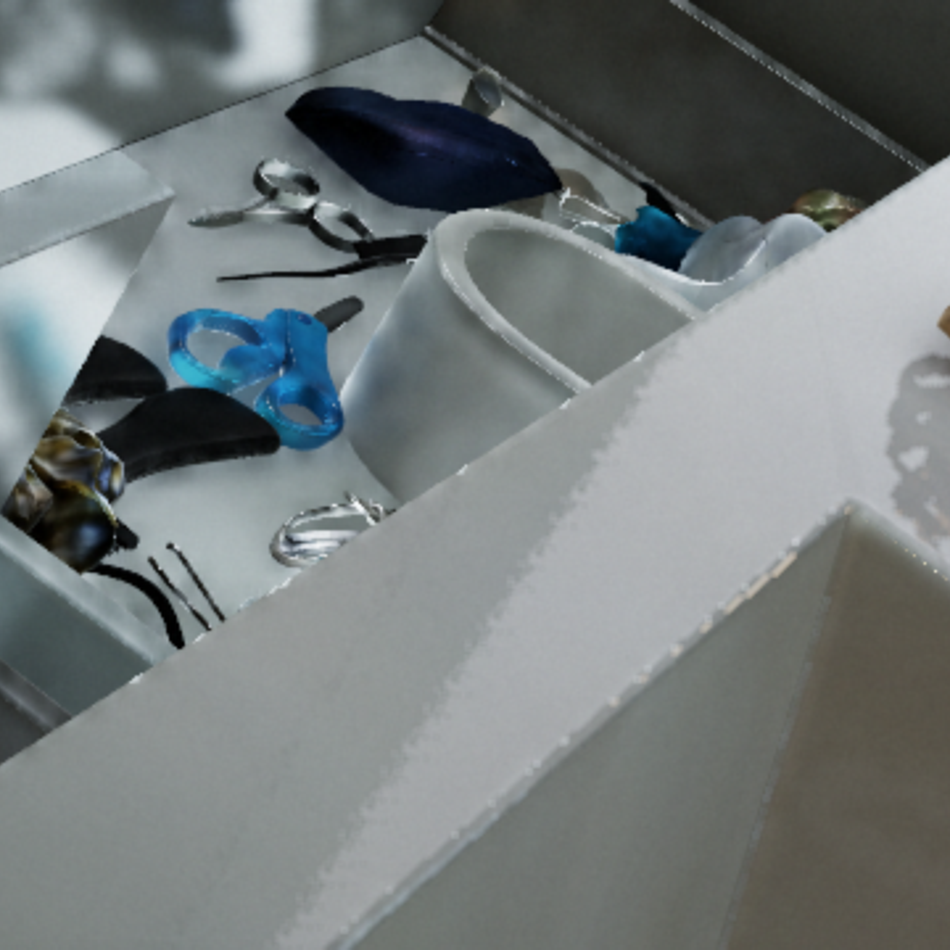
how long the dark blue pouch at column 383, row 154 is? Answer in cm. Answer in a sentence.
Judging from the image, the dark blue pouch at column 383, row 154 is about 10 centimeters long.
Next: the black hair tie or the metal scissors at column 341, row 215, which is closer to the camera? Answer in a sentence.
Of the black hair tie and the metal scissors at column 341, row 215, the shallower in depth is the black hair tie.
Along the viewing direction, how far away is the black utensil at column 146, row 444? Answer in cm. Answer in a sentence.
The black utensil at column 146, row 444 has a depth from the camera of 113 centimeters.
